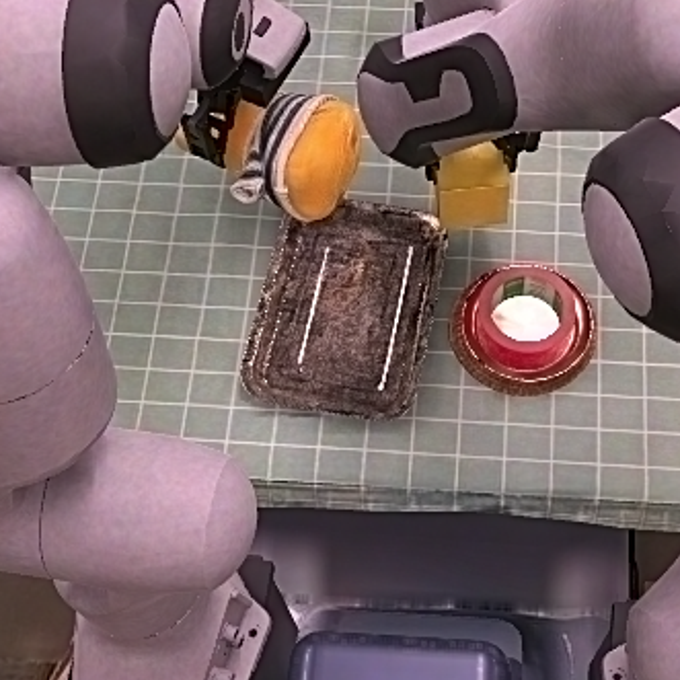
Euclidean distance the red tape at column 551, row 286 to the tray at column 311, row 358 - 26.4 cm
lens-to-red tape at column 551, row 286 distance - 121.0 cm
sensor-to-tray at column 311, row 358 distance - 124.7 cm
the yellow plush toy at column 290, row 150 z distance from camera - 118.4 cm
